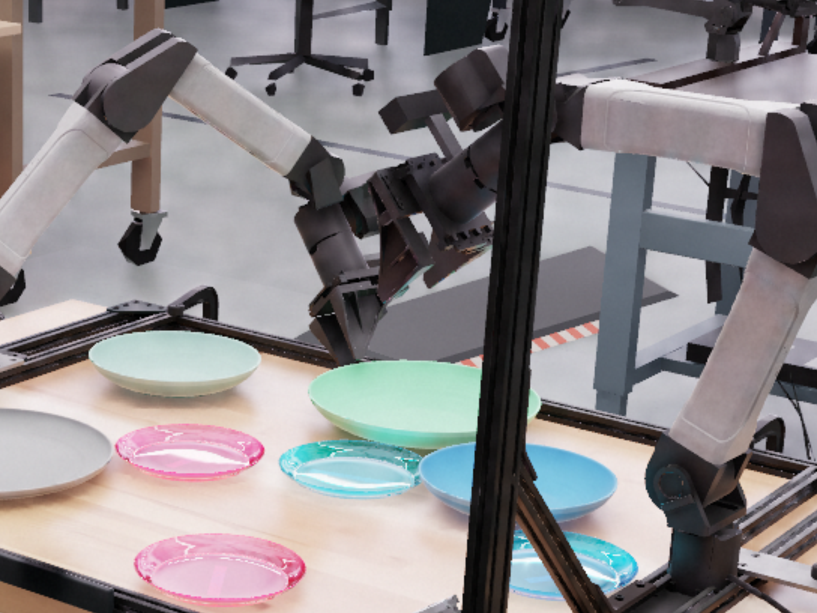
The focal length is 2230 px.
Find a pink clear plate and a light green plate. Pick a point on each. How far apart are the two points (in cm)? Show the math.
Pink clear plate: pixel (251, 561), depth ≈ 207.4 cm
Light green plate: pixel (153, 373), depth ≈ 260.8 cm
Offset across the image ≈ 23.5 cm
Depth offset = 260.8 - 207.4 = 53.4 cm
Total distance = √(offset across the image² + depth offset²) = √(23.5² + 53.4²) = 58.3 cm
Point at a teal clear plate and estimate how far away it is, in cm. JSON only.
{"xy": [323, 471], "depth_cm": 231.3}
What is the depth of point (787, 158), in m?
1.827
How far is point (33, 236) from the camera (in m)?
2.477
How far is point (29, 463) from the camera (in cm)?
230.2
